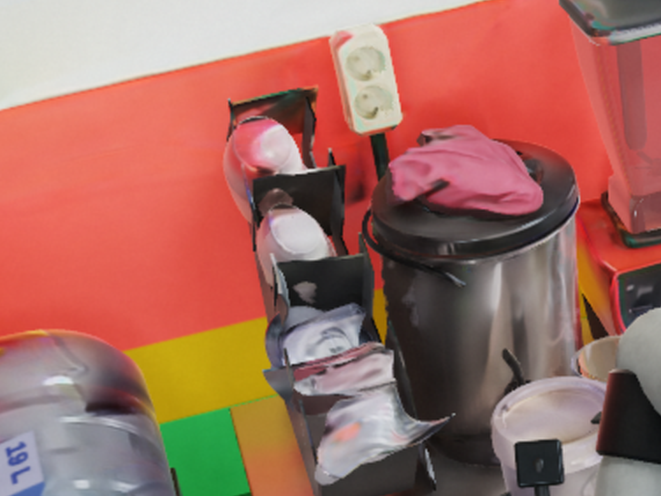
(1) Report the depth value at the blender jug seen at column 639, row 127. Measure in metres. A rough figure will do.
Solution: 2.2
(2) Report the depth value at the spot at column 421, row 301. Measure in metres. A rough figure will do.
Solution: 2.2
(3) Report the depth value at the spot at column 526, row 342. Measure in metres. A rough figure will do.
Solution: 2.2
